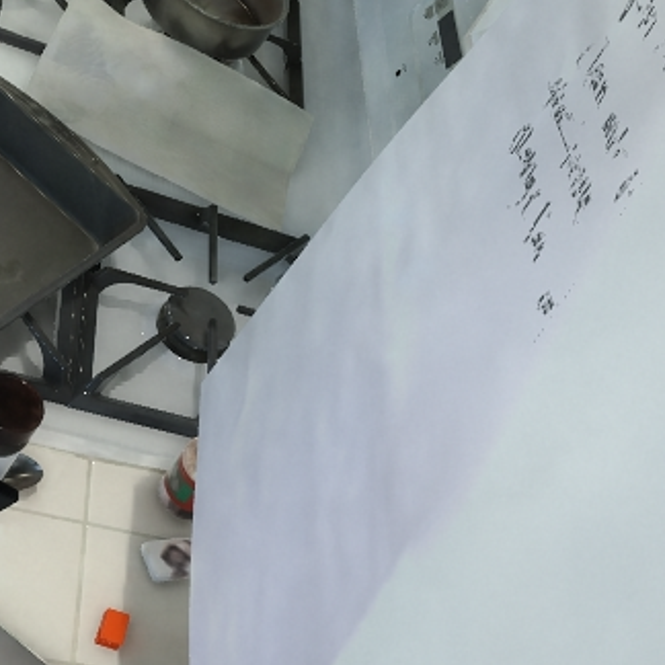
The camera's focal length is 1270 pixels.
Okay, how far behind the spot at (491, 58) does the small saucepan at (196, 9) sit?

about 67.6 cm

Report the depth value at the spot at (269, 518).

about 65.0 cm

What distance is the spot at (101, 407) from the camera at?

about 100.6 cm

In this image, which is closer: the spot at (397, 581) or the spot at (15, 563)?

the spot at (397, 581)

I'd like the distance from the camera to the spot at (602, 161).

about 48.5 cm

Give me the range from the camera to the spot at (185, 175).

about 123.1 cm

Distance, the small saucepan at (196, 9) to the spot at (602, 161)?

about 85.5 cm

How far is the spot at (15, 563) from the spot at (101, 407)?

about 16.5 cm

